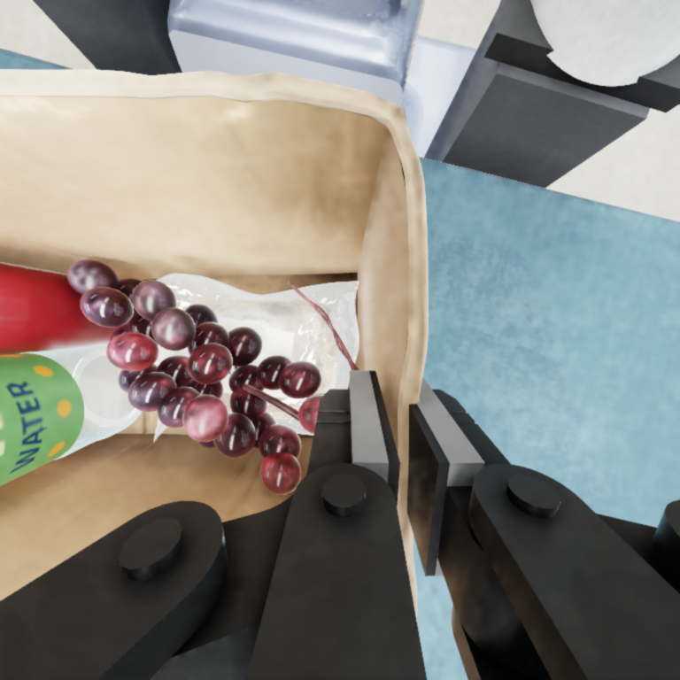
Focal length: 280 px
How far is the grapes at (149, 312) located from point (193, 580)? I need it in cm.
The distance is about 13.2 centimetres.
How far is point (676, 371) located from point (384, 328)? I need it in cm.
The distance is about 34.7 centimetres.
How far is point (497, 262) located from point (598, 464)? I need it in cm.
The distance is about 21.0 centimetres.
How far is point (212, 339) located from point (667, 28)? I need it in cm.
The distance is about 37.0 centimetres.
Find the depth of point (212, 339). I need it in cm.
That's 13.8 centimetres.
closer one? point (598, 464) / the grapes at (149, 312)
The grapes at (149, 312) is nearer the lens.
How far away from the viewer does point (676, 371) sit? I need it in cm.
The depth is 25.9 centimetres.
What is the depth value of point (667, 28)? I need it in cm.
19.9 centimetres, roughly.
